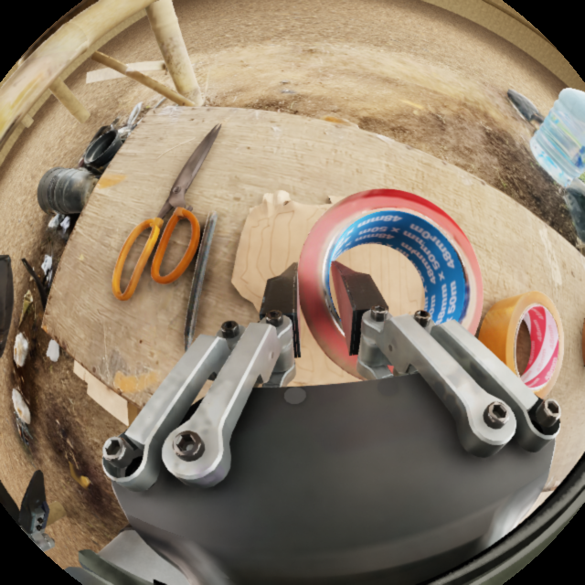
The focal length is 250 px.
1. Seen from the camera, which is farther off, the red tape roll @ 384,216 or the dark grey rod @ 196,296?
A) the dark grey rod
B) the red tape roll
A) the dark grey rod
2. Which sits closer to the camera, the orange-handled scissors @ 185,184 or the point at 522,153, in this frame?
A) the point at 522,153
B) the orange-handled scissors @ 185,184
B) the orange-handled scissors @ 185,184
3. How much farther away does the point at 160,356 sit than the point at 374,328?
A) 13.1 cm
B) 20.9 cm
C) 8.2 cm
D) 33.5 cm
A) 13.1 cm
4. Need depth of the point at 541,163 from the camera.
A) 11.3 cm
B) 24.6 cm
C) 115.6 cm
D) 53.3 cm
D) 53.3 cm
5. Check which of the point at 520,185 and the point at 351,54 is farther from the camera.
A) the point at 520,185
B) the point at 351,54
B) the point at 351,54
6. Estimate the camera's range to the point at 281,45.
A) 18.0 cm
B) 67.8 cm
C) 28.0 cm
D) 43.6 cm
B) 67.8 cm
